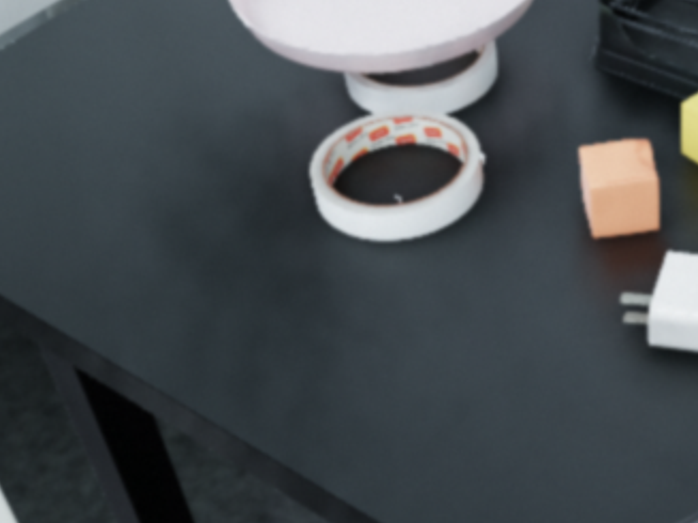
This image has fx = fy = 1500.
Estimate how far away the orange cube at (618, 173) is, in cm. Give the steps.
Real span ≈ 4.9 cm
Endpoints: (614, 141), (626, 234)
Apparent span = √((626 − 614)² + (234 − 141)²) = 94 px
Distance = focal length × real span ÷ apparent span = 1500 × 4.9 ÷ 94 = 78.2 cm
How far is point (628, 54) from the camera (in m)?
0.869
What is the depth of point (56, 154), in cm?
86.3
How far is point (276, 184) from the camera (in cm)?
82.9
